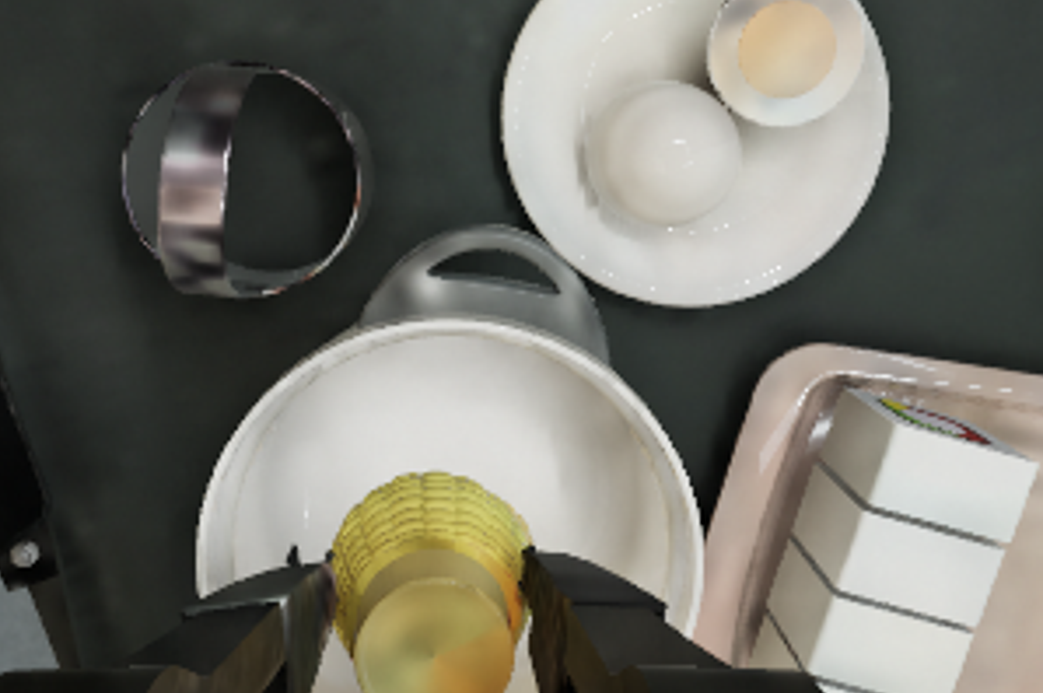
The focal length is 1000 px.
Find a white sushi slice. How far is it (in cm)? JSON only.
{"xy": [946, 579], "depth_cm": 24.4}
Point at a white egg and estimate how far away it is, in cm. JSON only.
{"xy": [670, 152], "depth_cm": 23.9}
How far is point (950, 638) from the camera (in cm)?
24.6
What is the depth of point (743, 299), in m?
0.276
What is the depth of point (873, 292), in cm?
27.5
